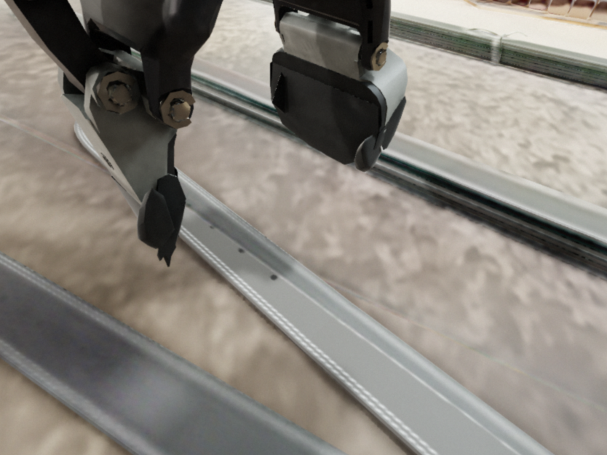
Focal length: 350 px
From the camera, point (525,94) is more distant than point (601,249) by 8 inches.
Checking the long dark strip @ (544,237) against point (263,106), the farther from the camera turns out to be point (263,106).
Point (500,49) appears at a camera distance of 18 inches.
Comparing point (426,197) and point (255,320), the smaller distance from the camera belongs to point (255,320).
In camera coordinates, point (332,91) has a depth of 5 inches.
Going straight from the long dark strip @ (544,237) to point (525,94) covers 11 inches.
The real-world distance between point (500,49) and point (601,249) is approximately 15 inches.
